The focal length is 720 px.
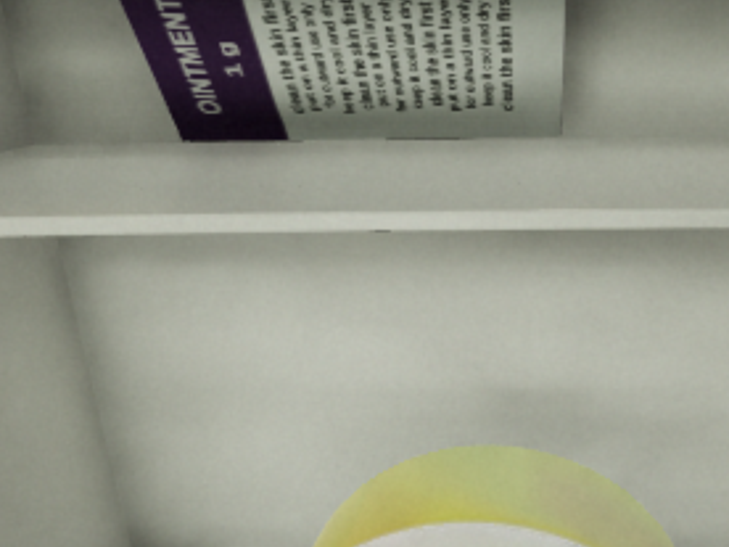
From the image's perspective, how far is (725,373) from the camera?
0.12 meters

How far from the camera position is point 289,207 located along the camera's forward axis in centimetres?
7.7

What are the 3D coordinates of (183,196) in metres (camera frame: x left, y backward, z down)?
(0.018, -0.086, -0.008)

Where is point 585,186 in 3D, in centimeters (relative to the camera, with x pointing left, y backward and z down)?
(-2.6, -7.9, -1.0)

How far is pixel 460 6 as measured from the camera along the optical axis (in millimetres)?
100

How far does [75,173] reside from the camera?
106mm

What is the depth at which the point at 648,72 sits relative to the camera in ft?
0.36

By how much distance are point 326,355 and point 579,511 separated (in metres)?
0.08

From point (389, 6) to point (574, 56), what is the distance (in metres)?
0.03

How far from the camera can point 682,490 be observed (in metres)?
0.13

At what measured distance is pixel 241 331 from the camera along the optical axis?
13.9 centimetres

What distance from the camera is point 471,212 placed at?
0.07 meters
